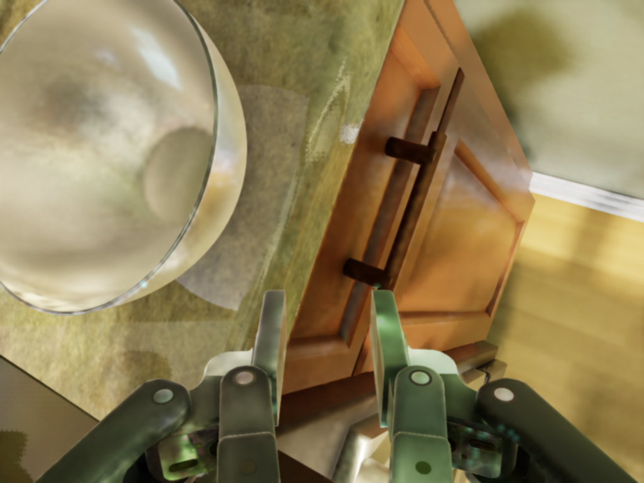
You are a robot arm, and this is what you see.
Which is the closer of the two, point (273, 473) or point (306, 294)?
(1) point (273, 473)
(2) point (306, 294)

(1)

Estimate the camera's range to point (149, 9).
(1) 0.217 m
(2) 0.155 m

(1)

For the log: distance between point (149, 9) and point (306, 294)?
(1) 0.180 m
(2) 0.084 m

(1)

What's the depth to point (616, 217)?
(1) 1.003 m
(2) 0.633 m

(1)

